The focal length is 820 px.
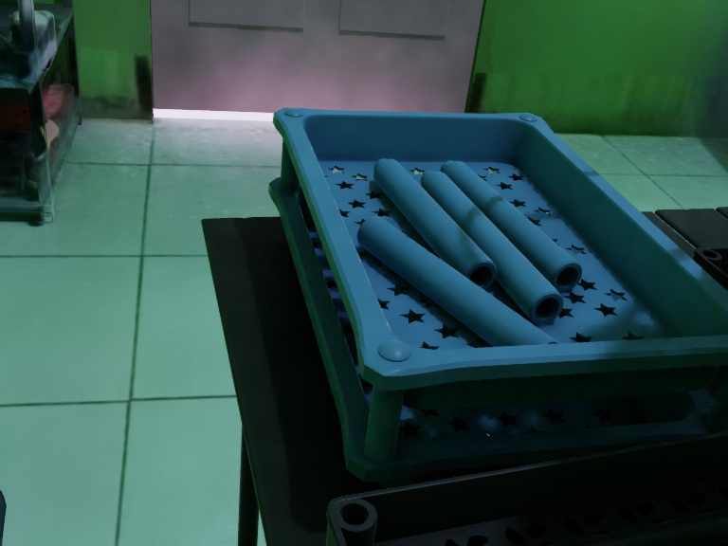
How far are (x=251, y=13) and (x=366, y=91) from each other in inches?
14.08

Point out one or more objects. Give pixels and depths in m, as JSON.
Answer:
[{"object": "blue cylinder", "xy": [429, 269], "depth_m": 0.400}]

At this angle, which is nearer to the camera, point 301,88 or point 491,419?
point 491,419

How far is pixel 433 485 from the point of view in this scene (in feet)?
0.957

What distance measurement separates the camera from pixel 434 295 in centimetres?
39.6

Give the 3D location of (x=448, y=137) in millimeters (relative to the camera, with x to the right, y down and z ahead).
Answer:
(58, -92, 559)

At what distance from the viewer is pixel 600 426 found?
1.377 ft

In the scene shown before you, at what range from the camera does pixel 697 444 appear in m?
0.329

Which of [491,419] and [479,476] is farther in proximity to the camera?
[491,419]

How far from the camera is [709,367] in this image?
359 mm

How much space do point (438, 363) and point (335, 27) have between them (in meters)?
1.866

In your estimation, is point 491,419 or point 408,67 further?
point 408,67

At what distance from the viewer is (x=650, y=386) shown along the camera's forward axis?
35.7 cm

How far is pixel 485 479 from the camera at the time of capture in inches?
11.76

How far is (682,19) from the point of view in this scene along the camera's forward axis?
2.202 meters

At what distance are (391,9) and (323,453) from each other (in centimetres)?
182.5

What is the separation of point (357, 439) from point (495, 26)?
6.350 ft

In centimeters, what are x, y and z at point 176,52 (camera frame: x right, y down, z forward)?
(-45.9, -54.0, 201.9)
